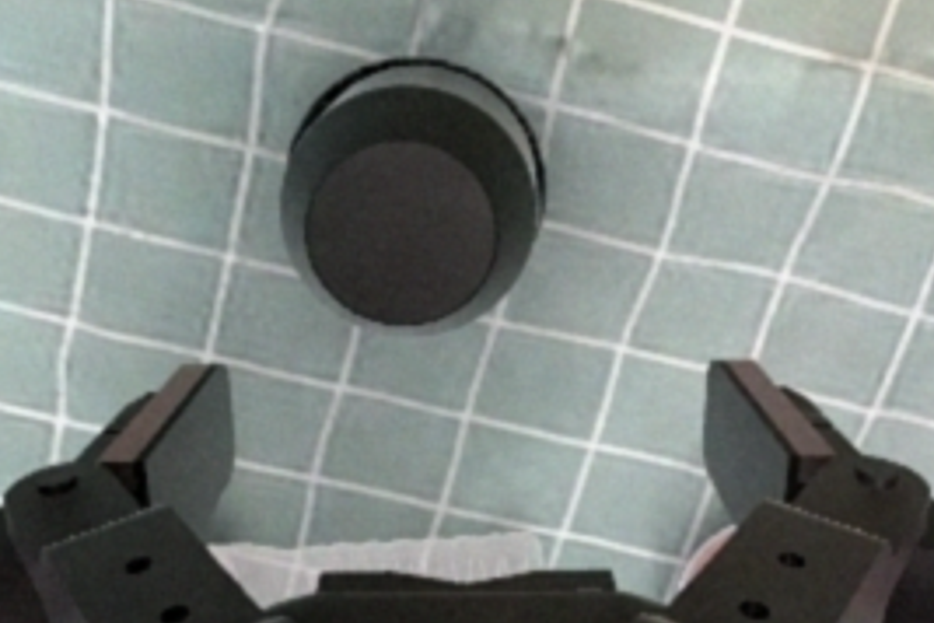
the black tapered cylinder how wide
1) 10.0 cm 2) 21.3 cm 3) 6.9 cm 4) 14.6 cm
3
